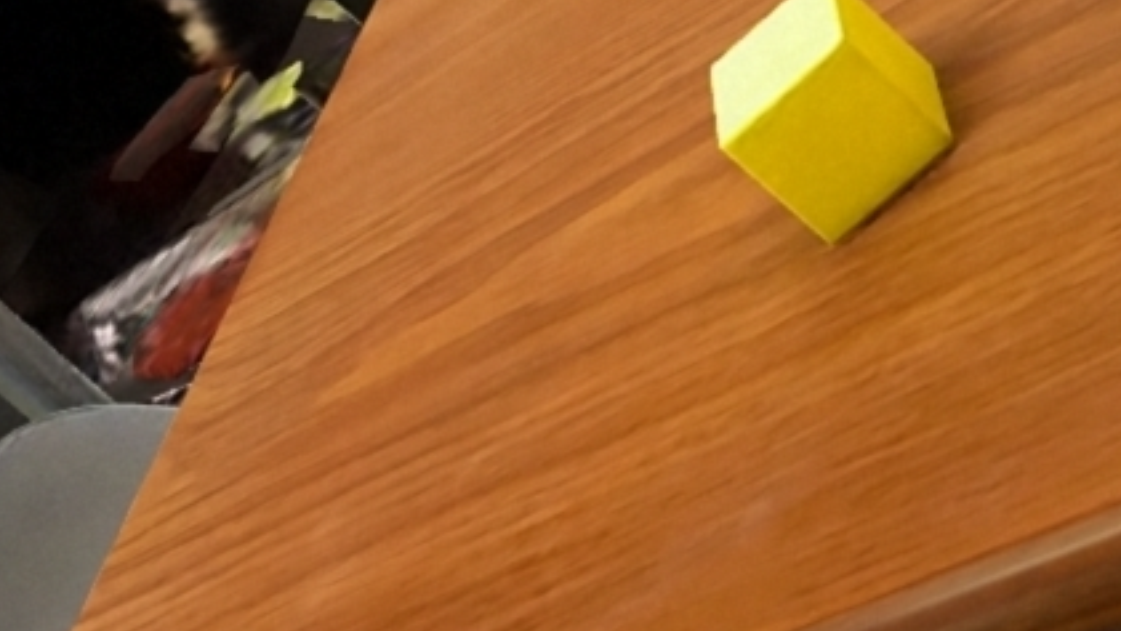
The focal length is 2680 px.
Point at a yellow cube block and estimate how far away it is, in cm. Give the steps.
Position in the image: (816, 121)
Edges: (756, 27), (899, 188)
Span in pixels = √((899 − 756)² + (188 − 27)²) = 215 px
Real span ≈ 3.9 cm
Distance from the camera = focal length × real span / span in pixels = 2680 × 3.9 / 215 = 48.6 cm
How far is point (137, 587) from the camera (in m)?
0.60
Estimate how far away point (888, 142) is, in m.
0.46
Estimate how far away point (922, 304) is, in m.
0.44
